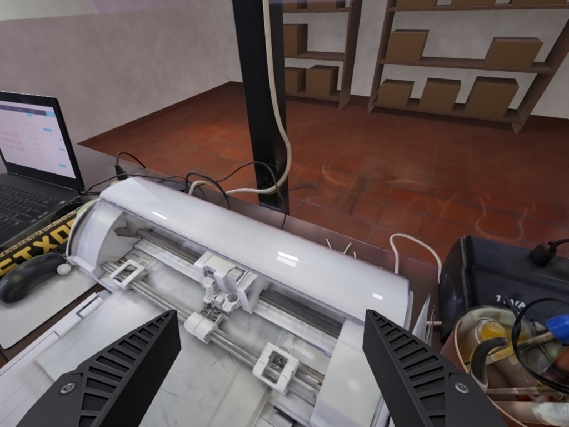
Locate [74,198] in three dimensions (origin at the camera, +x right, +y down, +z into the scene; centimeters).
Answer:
(-56.1, -4.1, 65.5)

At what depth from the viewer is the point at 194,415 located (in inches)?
11.85

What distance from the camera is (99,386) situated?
97 mm

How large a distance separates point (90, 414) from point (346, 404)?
265mm

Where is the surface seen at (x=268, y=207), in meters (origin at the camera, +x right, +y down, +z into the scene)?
(-0.048, -0.019, 0.720)

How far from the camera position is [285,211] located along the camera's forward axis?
1.763ft

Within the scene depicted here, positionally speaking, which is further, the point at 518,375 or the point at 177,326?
the point at 518,375

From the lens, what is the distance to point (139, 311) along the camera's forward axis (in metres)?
0.41

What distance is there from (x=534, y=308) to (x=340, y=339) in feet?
0.91

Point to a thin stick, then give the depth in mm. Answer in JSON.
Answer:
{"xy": [522, 391], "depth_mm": 285}

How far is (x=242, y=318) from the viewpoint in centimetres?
38.9

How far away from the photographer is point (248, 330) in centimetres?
37.5

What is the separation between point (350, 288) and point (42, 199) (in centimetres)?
81.9

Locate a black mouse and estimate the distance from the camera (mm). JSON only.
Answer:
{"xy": [16, 287], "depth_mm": 456}

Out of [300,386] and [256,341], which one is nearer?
[300,386]

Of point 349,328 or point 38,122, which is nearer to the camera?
point 349,328

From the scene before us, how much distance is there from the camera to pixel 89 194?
710 millimetres

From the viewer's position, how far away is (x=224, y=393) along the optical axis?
1.040 feet

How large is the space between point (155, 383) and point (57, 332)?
1.349 feet
